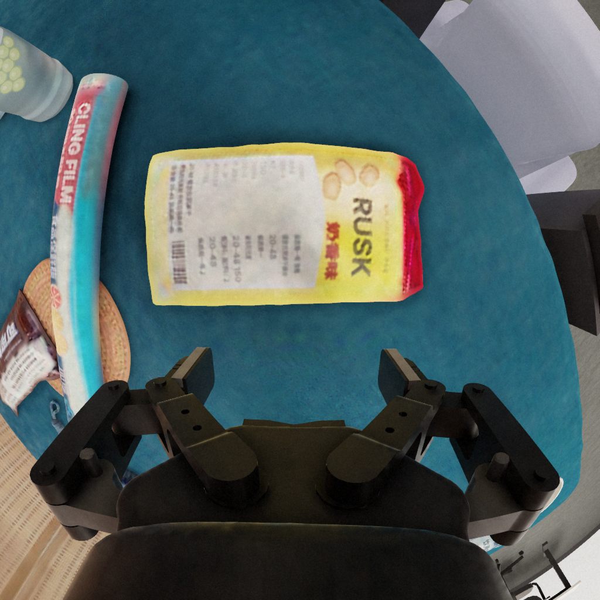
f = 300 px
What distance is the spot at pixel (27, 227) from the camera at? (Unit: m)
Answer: 0.202 m.
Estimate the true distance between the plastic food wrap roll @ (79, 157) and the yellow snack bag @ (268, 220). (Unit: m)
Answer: 0.153 m.
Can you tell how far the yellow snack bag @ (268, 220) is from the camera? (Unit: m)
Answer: 0.159 m.
